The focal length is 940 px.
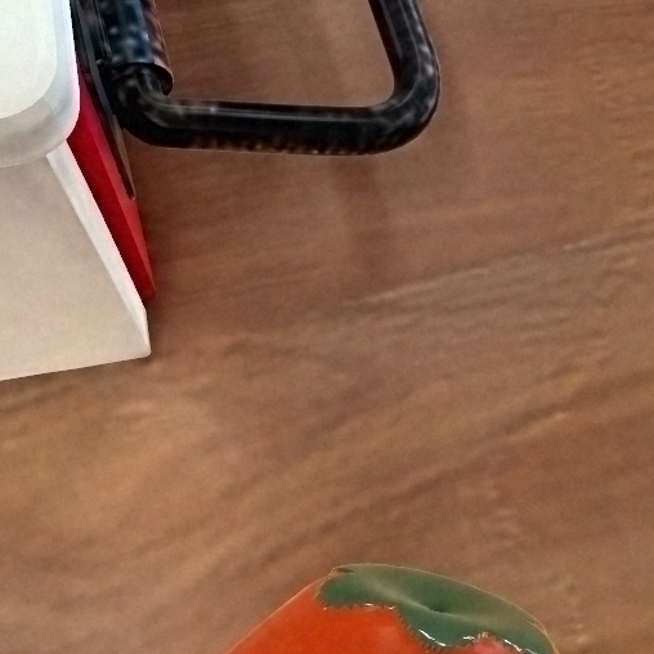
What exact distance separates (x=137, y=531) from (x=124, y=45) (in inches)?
3.55

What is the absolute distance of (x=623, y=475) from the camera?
189 millimetres

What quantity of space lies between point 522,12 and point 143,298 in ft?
0.377

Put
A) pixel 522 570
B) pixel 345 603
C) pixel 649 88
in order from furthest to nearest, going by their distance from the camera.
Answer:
pixel 649 88, pixel 522 570, pixel 345 603

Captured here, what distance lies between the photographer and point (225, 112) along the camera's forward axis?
0.162m

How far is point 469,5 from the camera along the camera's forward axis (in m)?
0.225

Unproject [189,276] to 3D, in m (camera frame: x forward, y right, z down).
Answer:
(0.200, -0.029, -0.011)

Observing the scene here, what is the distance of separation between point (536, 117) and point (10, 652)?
0.157 meters

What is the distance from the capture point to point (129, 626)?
17.8 centimetres

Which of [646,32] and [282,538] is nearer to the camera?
[282,538]

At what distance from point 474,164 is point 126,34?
0.282 ft

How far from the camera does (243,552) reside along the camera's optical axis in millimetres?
182

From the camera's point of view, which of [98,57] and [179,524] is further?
[179,524]

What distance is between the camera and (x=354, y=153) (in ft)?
0.550

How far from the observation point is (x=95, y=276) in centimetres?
15.1

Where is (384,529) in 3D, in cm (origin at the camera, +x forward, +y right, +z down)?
(18.5, 1.1, 3.9)

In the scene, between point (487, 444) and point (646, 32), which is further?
point (646, 32)

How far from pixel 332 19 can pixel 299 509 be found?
11.6cm

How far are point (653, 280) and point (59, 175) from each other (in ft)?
0.441

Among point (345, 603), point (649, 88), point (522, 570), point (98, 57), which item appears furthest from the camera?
point (649, 88)

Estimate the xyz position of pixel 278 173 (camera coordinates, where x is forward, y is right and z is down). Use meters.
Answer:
(0.209, -0.011, -0.034)

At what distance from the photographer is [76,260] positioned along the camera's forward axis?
5.69 inches

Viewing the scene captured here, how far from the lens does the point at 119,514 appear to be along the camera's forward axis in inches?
7.25
